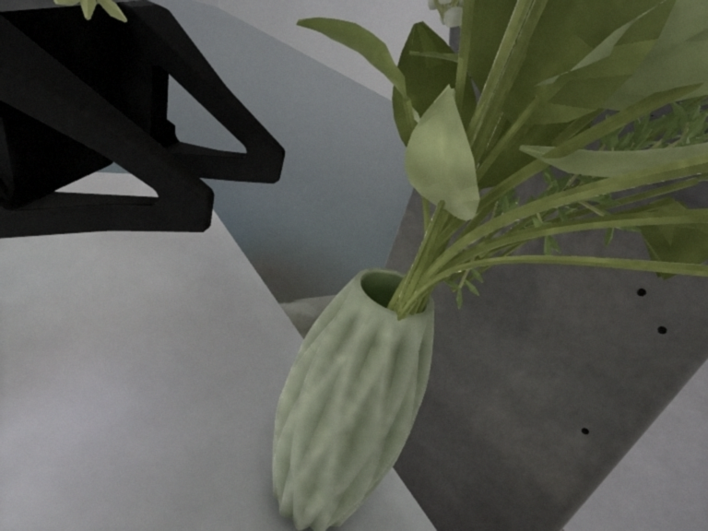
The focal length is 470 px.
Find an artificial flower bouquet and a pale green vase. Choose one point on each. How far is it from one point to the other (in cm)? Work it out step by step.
Artificial flower bouquet: at (542, 47), depth ≈ 8.5 cm
Pale green vase: at (331, 428), depth ≈ 17.4 cm
Gap in the image plane ≈ 11.0 cm
Depth gap = 17.4 − 8.5 = 8.9 cm
Straight-line distance = √(gap in the image plane² + depth gap²) = √(11.0² + 8.9²) = 14.1 cm
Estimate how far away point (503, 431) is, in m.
0.30
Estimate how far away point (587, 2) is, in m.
0.07
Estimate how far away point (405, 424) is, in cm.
18.0
